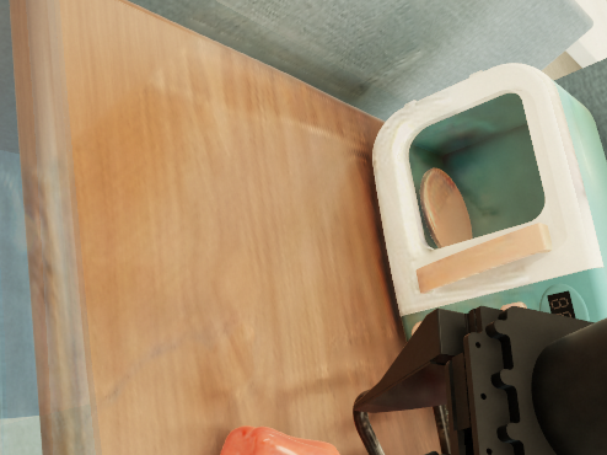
### Give me the depth of the surface at x=295, y=306. Answer in centimeters. Leave out the unit.
42.7

### is the surface at x=462, y=322 further away than 40 centimetres from cam
no

### Can you measure the surface at x=536, y=245 to the surface at x=528, y=22? Answer in centimeters. Leave out the unit.
30.2

